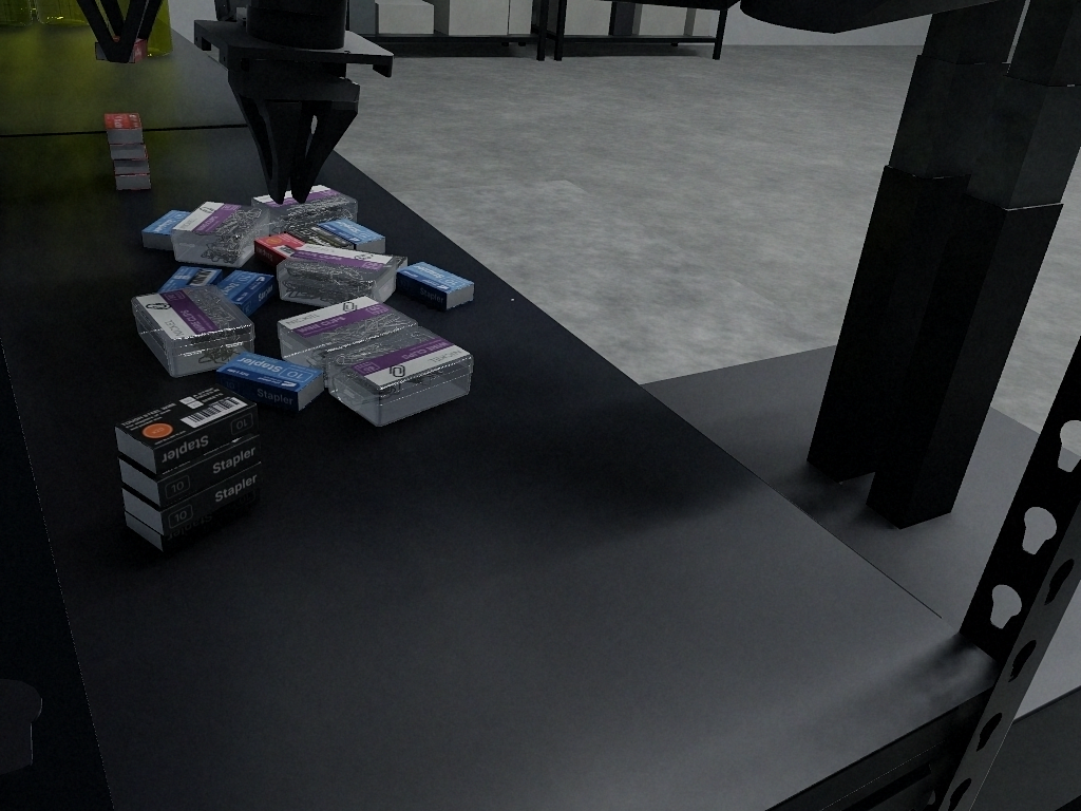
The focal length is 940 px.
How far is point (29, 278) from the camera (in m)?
0.626
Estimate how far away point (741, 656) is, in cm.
37.3
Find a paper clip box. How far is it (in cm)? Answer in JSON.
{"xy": [306, 347], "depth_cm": 52.6}
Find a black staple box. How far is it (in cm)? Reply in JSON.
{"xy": [200, 507], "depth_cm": 39.5}
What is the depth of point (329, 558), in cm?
40.4
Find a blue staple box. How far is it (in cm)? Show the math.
Position in the image: (259, 373)
Endpoints: (218, 368), (320, 394)
Size in pixels = √((320 - 218)² + (394 - 368)²) = 105 px
True size ≈ 5.6 cm
Depth = focal length × true size / size in pixels = 940 × 5.6 / 105 = 50.1 cm
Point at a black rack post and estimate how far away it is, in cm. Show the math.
Position in the image: (1054, 485)
Endpoints: (986, 566), (1070, 601)
Size in pixels = √((1070 - 986)² + (601 - 566)²) = 91 px
True size ≈ 3.6 cm
Depth = focal length × true size / size in pixels = 940 × 3.6 / 91 = 37.2 cm
